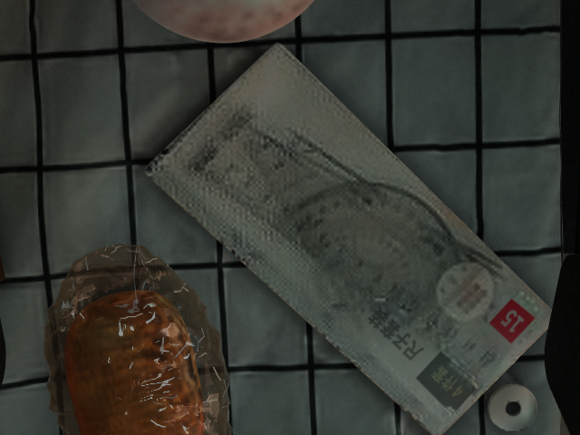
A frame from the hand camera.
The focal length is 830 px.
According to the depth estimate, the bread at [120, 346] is 32.9 cm from the camera.
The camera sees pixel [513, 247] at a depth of 37.2 cm.
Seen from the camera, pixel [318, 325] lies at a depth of 36.6 cm.
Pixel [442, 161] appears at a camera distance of 36.7 cm.
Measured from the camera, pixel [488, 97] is 36.3 cm away.
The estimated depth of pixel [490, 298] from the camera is 36.5 cm.
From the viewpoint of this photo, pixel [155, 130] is 36.2 cm away.
